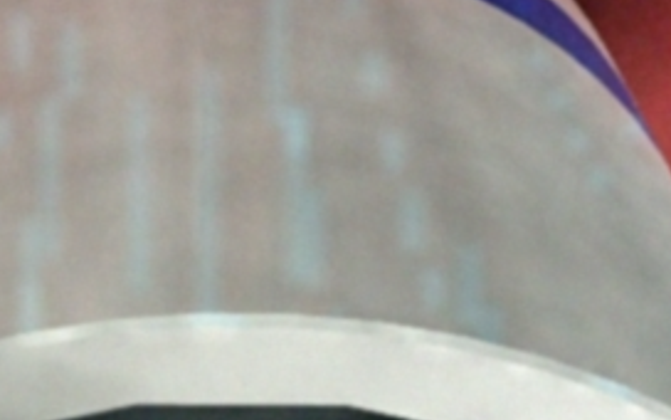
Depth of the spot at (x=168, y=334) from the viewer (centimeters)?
4.5 centimeters
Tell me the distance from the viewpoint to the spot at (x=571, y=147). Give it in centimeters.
6.4 centimeters
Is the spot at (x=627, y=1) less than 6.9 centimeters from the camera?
Nope
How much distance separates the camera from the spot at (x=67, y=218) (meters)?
0.051 meters
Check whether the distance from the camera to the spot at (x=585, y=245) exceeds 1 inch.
Yep
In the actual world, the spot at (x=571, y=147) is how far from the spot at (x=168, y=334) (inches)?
1.0 inches
